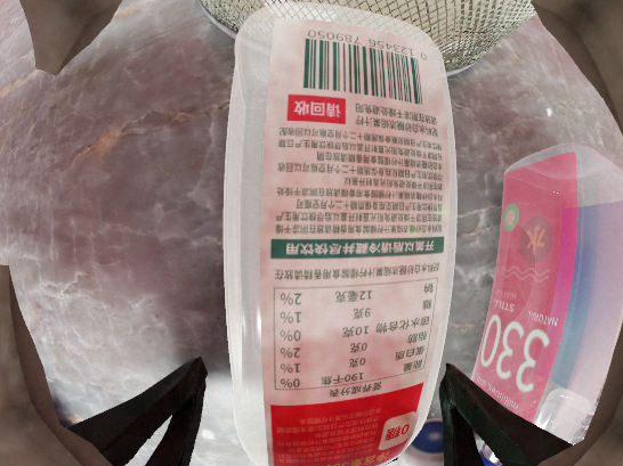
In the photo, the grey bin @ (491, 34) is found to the right of the gripper.
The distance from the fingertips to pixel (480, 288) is 9 cm.
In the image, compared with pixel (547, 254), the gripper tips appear lower.
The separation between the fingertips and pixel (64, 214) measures 15 cm.
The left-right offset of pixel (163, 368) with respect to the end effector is 8 cm left.
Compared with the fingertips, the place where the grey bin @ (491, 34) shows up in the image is higher.
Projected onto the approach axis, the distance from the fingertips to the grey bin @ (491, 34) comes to 5 cm.
